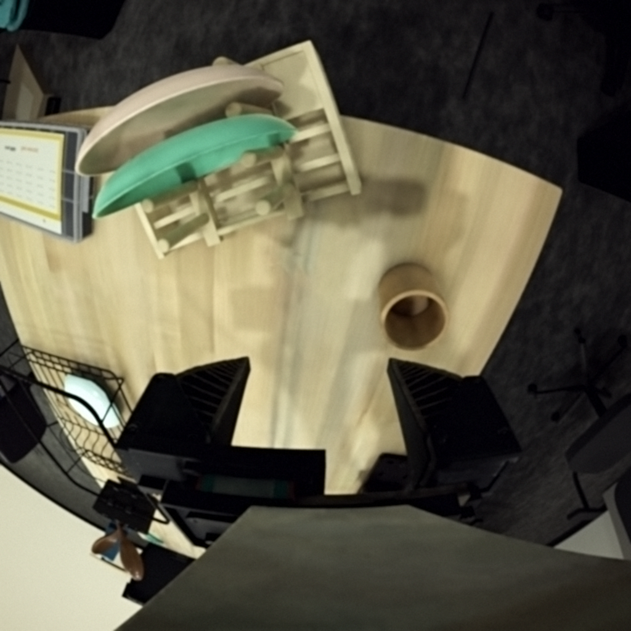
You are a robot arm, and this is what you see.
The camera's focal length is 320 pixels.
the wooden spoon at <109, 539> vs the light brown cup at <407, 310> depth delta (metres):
0.231
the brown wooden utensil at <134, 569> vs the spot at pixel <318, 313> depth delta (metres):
0.138
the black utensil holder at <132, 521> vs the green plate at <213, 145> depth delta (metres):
0.423
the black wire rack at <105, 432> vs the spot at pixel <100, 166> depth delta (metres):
0.207
